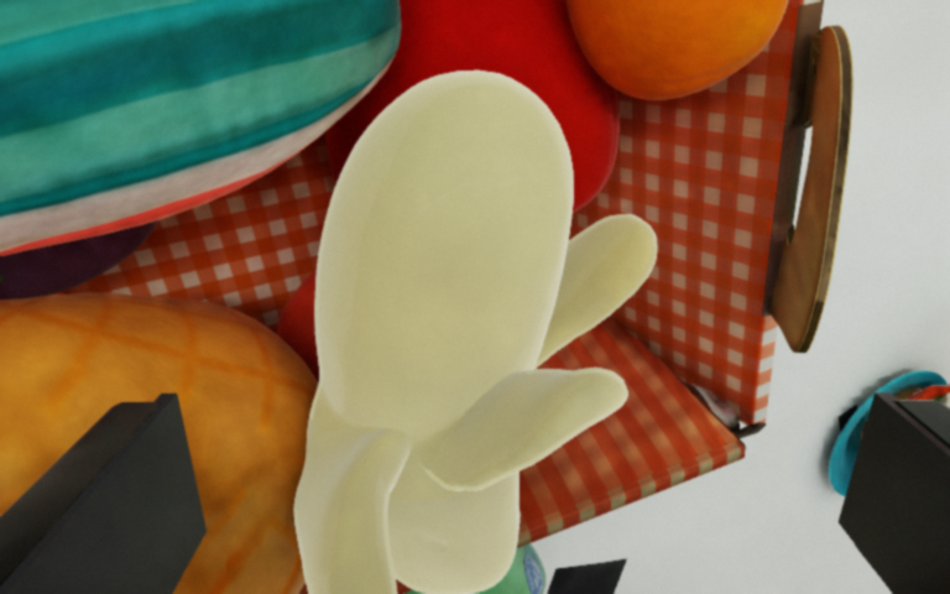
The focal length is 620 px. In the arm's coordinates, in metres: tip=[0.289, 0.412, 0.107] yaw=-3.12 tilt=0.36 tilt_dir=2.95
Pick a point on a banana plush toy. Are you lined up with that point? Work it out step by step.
Banana plush toy: pixel (505, 277)
Going straight down, the gripper lands at: (467, 337)
Error right in the picture ≈ 0.007 m
Error up in the picture ≈ 0.011 m
Picture right, in the arm's axes = (cos(yaw), sin(yaw)) = (cos(-3.12), sin(-3.12)) = (-1.000, -0.022)
Picture up, in the arm's axes = (-sin(yaw), cos(yaw)) = (0.022, -1.000)
Move = error right × picture right + error up × picture up = 0.007 × (-1.000, -0.022) + 0.011 × (0.022, -1.000) = (-0.007, -0.011) m
Goal = tip + move = (0.289, 0.412) + (-0.007, -0.011) = (0.282, 0.401) m
Distance to move = √((-0.007)² + (-0.011)²) = 0.013 m
Lined up (within 0.02 m)? 0.013 < 0.02, so yes
